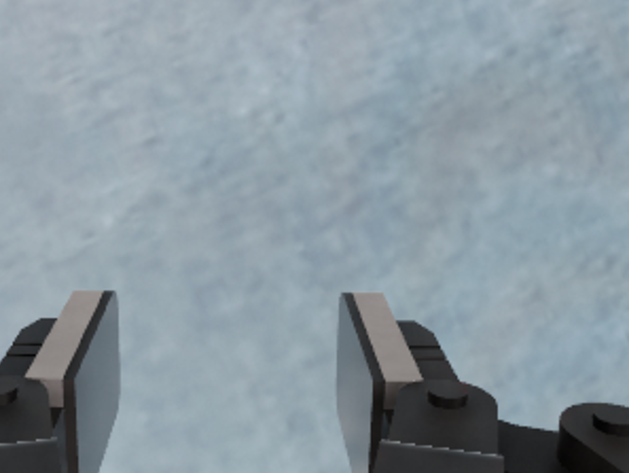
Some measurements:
What's the depth to point x=627, y=143?
(1) 103.1 cm
(2) 196.7 cm
(3) 28.3 cm
(4) 54.0 cm
Answer:
(3)
Point x=314, y=9 to point x=34, y=147, how far?
(1) 8.9 cm
(2) 25.7 cm
(3) 15.2 cm
Answer:
(1)
What's the camera's distance to point x=157, y=225?
(1) 14.4 cm
(2) 26.9 cm
Answer:
(2)
Along the viewing direction, how far away is point x=420, y=331?
(1) 9.3 cm
(2) 15.0 cm
(3) 24.1 cm
(4) 38.9 cm
Answer:
(2)
